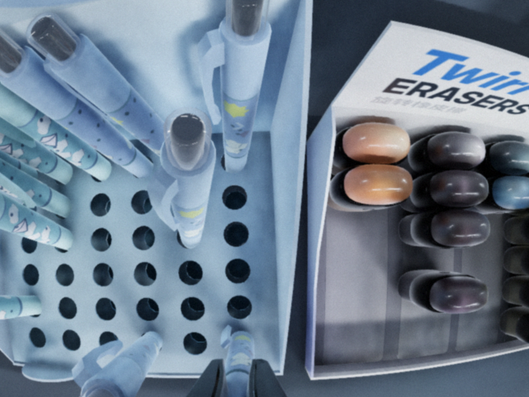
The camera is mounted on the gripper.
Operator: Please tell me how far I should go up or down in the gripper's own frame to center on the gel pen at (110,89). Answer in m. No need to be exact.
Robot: up: 0.08
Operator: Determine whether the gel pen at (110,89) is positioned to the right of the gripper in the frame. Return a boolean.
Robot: false
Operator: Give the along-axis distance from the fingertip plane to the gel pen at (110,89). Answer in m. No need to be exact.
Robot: 0.02
